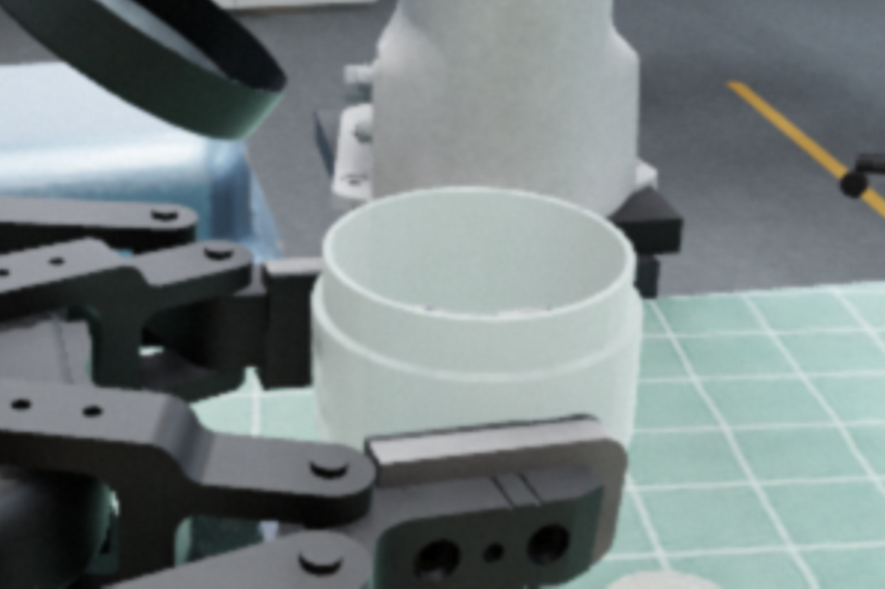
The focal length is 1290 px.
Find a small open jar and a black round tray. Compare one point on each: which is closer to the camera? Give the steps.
Small open jar: at (368, 368), depth ≈ 18.4 cm
Black round tray: at (149, 69), depth ≈ 28.3 cm
Depths: 18.4 < 28.3
Answer: small open jar
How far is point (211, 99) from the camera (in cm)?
29.3
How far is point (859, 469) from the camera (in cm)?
50.3
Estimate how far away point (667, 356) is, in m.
0.58
